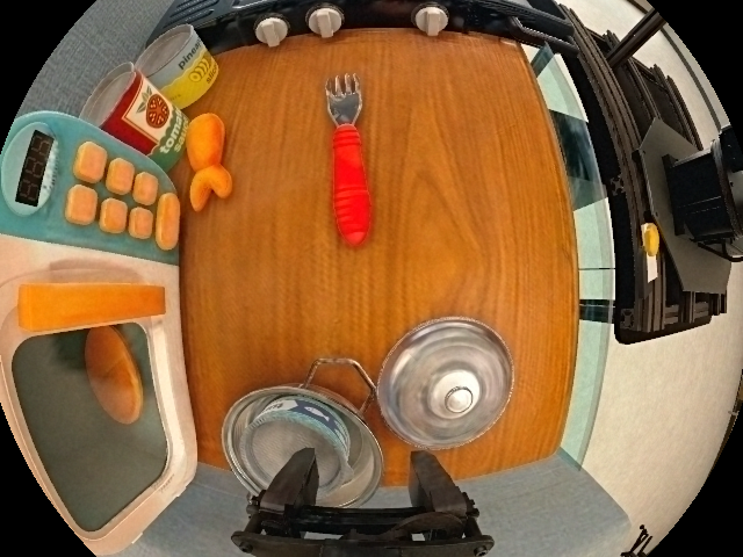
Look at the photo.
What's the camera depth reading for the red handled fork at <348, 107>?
16.5 cm

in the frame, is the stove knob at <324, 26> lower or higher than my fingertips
higher

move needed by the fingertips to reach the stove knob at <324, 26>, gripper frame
3.5 cm left, 32.1 cm up, 1.9 cm forward

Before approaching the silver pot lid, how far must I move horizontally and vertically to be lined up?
3.3 cm right, 3.9 cm up

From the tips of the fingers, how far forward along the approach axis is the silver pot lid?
2.2 cm

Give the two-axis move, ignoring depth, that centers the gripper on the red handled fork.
1.1 cm left, 22.8 cm up

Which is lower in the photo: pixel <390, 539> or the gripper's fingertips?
pixel <390, 539>

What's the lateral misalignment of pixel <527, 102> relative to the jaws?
13.9 cm right

